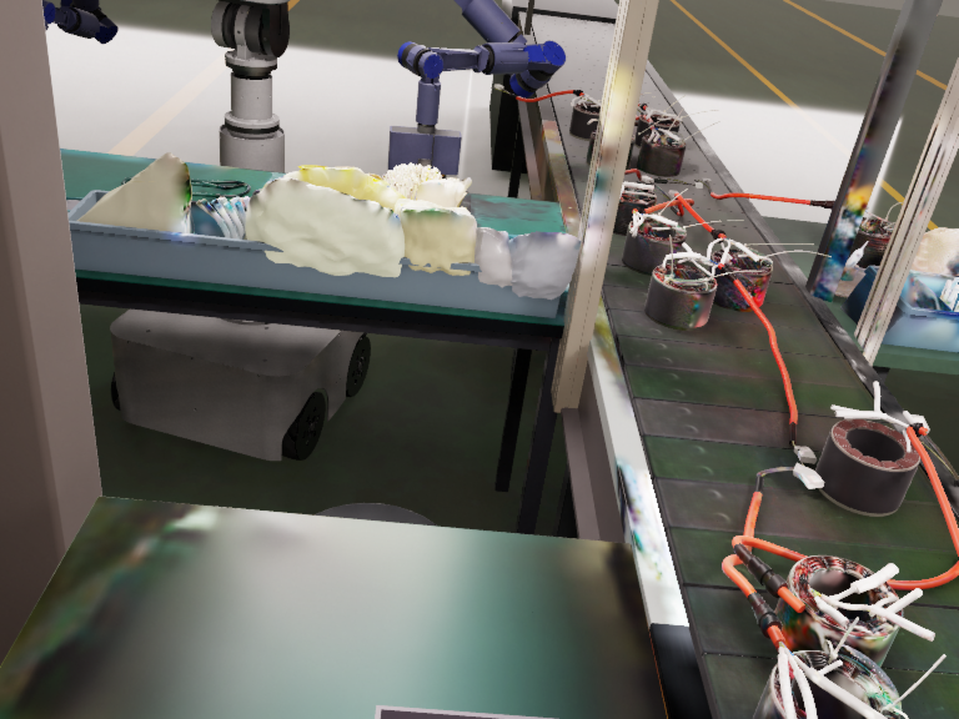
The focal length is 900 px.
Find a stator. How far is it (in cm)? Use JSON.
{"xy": [803, 682], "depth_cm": 79.5}
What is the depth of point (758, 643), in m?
0.98
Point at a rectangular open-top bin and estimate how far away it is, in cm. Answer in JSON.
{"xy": [435, 288], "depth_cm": 155.8}
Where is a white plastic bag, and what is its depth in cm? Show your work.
Location: (553, 255)
Edges: (510, 263), (575, 267)
Span in pixels = sqrt((575 - 510)**2 + (267 - 263)**2) = 65 px
Real span ~ 10.9 cm
Depth = focal length * real span / span in pixels = 900 * 10.9 / 65 = 150.9 cm
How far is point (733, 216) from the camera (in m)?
2.17
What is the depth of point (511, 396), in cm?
227.8
